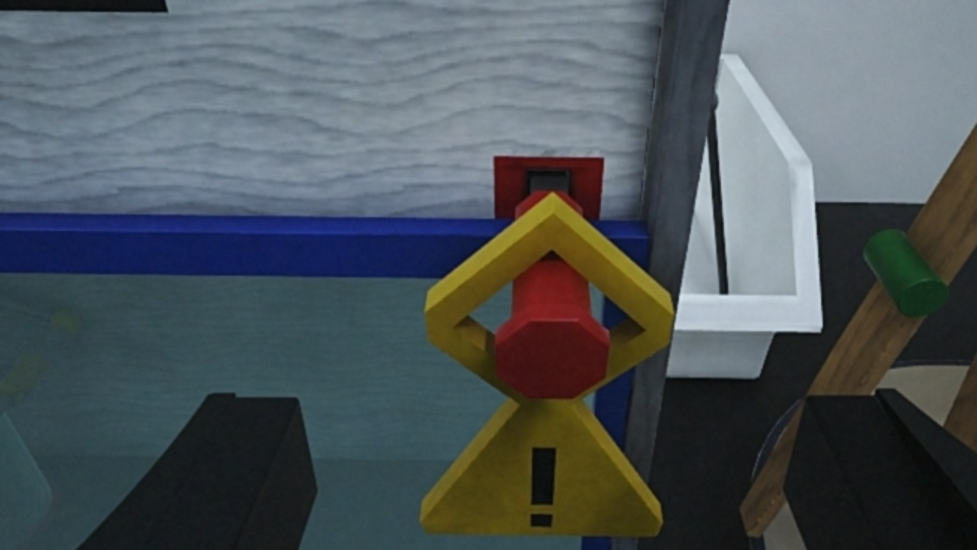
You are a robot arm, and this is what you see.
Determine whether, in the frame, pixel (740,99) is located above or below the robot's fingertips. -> above
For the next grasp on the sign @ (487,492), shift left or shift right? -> left
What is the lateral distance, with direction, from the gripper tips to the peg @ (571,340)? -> right by 0.004 metres
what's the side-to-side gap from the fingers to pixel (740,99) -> right by 0.128 metres
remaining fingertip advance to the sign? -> 0.042 metres
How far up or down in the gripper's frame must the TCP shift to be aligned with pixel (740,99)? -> down by 0.048 metres
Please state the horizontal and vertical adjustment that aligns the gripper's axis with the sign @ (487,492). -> left by 0.013 metres and down by 0.054 metres
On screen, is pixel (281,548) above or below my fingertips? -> below
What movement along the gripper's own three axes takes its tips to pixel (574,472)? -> right by 0.008 metres, down by 0.047 metres and forward by 0.041 metres
